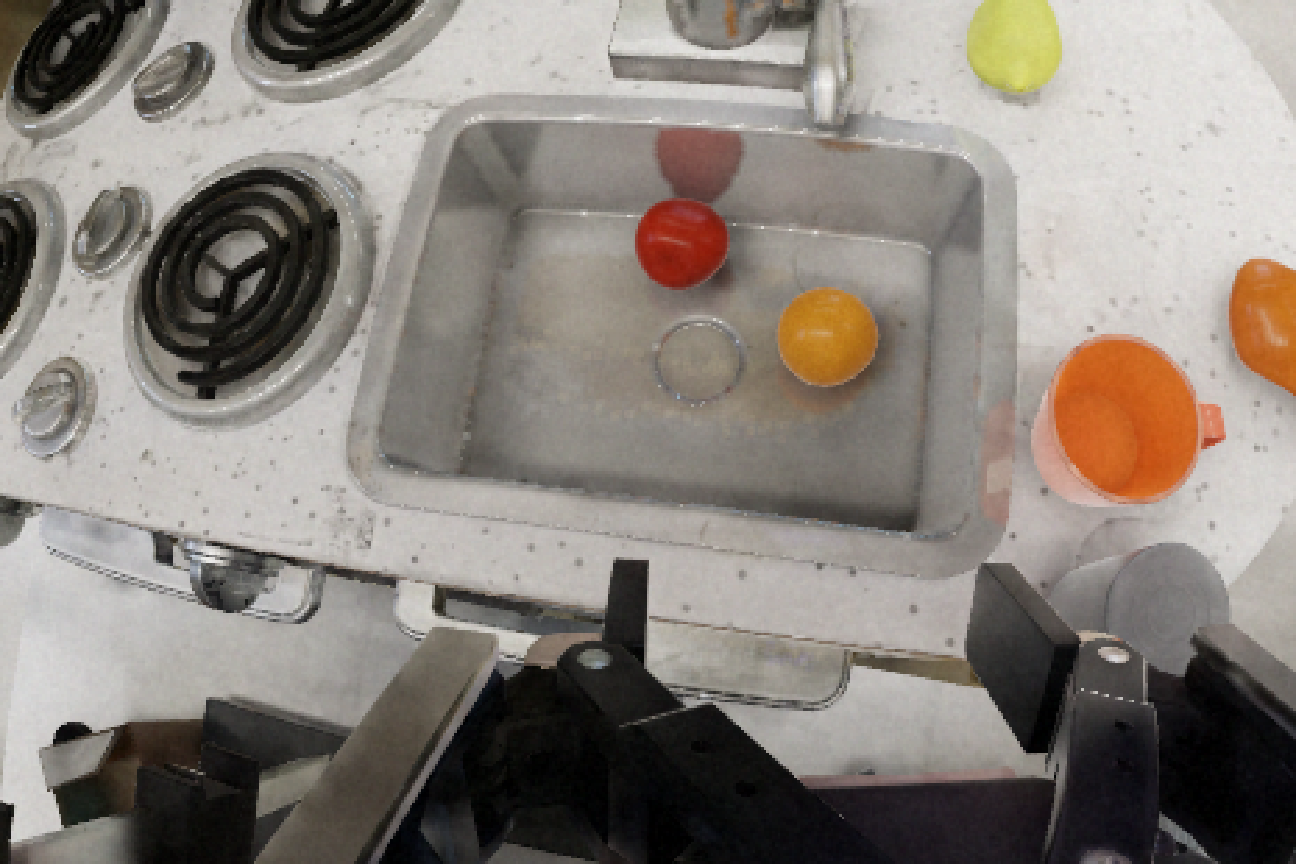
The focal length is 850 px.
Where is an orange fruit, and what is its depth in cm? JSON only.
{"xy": [809, 333], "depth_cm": 33.9}
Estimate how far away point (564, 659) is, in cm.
11.6
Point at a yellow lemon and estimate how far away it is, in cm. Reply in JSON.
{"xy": [1021, 62], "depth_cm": 29.1}
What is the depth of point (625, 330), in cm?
39.1
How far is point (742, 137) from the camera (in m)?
0.34
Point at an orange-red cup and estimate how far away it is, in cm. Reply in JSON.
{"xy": [1082, 444], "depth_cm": 28.7}
